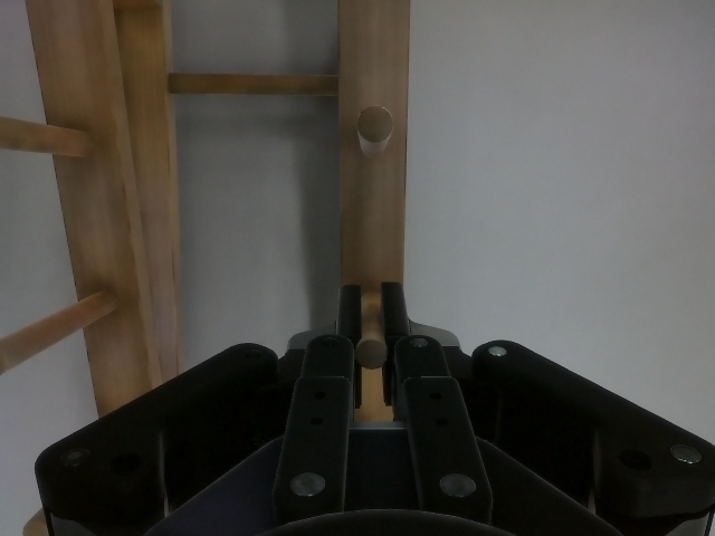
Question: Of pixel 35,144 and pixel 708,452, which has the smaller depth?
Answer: pixel 708,452

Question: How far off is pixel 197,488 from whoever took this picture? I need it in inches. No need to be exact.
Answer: roughly 6 inches

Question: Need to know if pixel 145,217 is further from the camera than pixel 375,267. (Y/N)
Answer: Y

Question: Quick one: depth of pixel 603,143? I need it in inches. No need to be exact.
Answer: roughly 13 inches

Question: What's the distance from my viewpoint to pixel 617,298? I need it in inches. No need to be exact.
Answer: roughly 13 inches

